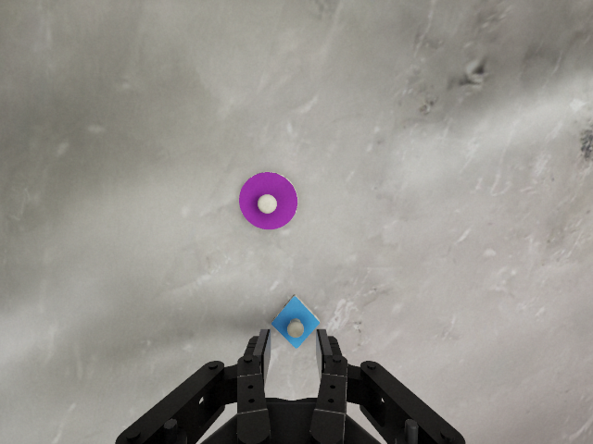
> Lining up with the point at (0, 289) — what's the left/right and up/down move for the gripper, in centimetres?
Shift 24 cm to the left and 3 cm up.
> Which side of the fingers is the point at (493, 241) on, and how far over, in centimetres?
Around 15 cm to the right.
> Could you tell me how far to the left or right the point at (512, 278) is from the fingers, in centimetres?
About 17 cm to the right.
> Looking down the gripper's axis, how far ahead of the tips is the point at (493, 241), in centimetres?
Approx. 2 cm.
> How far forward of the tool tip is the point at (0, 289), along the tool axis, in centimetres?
Still 3 cm.
